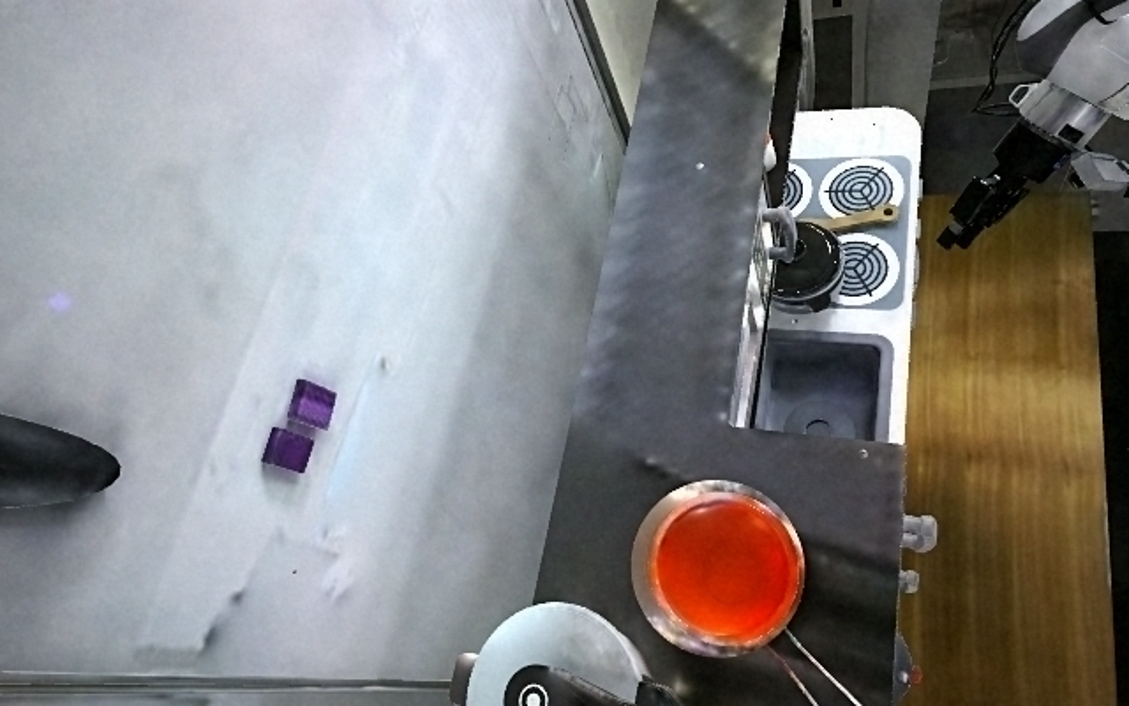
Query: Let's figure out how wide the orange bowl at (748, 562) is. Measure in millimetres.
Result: Approximately 112mm
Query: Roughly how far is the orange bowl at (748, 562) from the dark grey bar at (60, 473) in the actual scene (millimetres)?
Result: Approximately 494mm
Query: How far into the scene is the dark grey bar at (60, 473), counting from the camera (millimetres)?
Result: Approximately 463mm
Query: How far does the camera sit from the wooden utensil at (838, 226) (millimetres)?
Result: Approximately 1086mm
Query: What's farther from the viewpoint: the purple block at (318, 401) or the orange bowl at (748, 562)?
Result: The purple block
